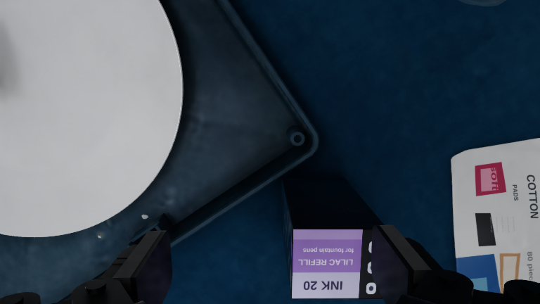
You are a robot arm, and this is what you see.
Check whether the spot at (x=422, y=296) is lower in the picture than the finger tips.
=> Yes.
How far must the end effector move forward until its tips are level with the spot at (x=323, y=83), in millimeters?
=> Along the gripper's pointing direction, the spot at (x=323, y=83) lies ahead of the fingertips by 140 mm.
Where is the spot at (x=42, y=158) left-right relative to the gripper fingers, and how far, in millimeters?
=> The side-to-side move that centers the gripper on the spot at (x=42, y=158) is 156 mm to the left.
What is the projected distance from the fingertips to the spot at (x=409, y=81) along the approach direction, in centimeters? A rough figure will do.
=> Measured along the approach axis, the fingertips are short of the spot at (x=409, y=81) by 14 cm.
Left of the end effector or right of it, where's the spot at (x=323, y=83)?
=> Aligning the TCP with the spot at (x=323, y=83) requires a shift to the right.
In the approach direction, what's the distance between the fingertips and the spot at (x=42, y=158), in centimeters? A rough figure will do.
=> Moving straight along its axis, the tool tip reaches the level of the spot at (x=42, y=158) after 13 cm.
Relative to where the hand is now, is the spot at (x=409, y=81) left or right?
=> The spot at (x=409, y=81) lies to the gripper's right.
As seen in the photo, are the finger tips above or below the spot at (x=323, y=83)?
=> In the photo, the finger tips are below the spot at (x=323, y=83).
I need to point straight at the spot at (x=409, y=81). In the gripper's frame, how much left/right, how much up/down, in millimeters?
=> To line the gripper up with the spot at (x=409, y=81) in its own frame, it should move 100 mm to the right and 61 mm up.
